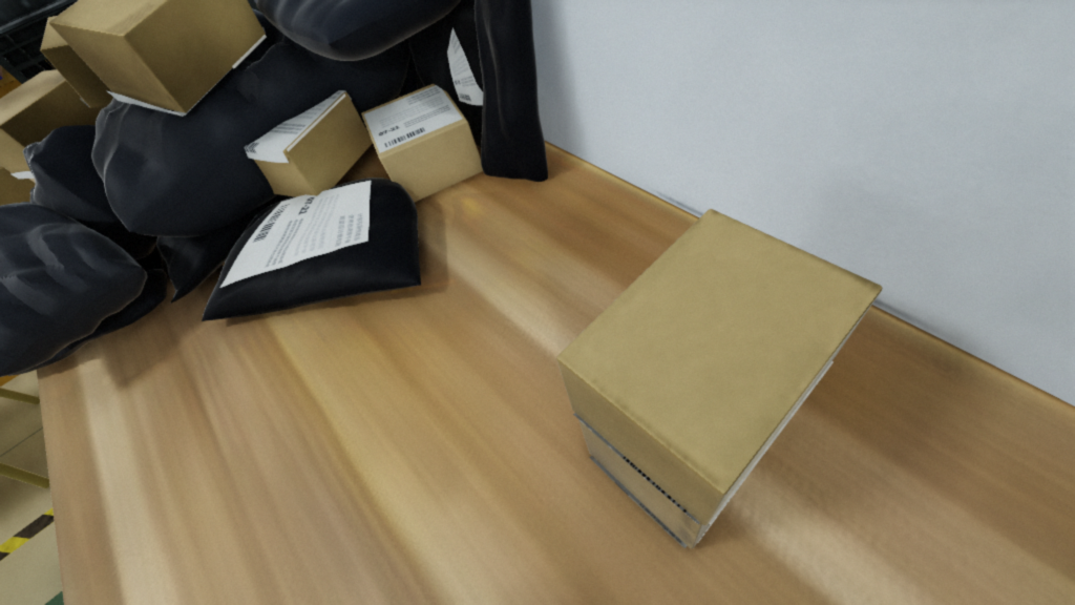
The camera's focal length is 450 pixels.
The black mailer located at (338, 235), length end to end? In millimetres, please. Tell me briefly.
Roughly 211 millimeters at its longest.

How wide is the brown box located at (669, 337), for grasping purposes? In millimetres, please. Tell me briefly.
The brown box located at (669, 337): about 92 millimeters.

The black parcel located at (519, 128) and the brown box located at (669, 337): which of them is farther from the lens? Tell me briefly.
Farther: the black parcel

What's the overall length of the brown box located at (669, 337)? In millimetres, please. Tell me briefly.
Approximately 139 millimeters.

